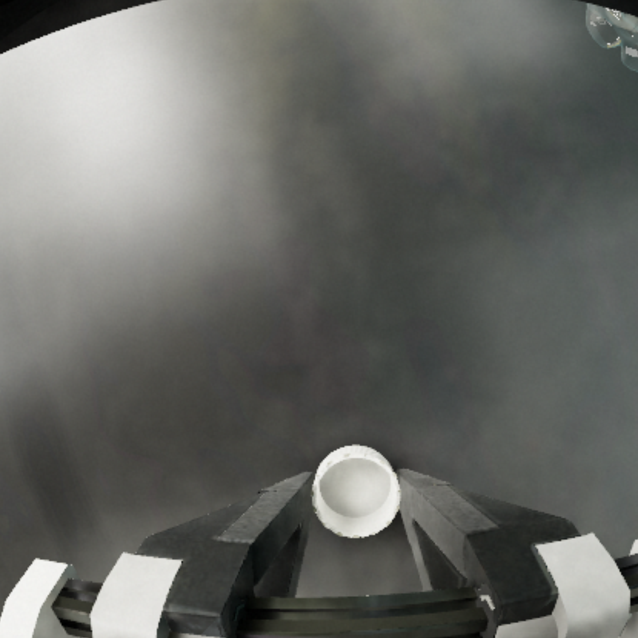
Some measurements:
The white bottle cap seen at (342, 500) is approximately 3.0cm in width.
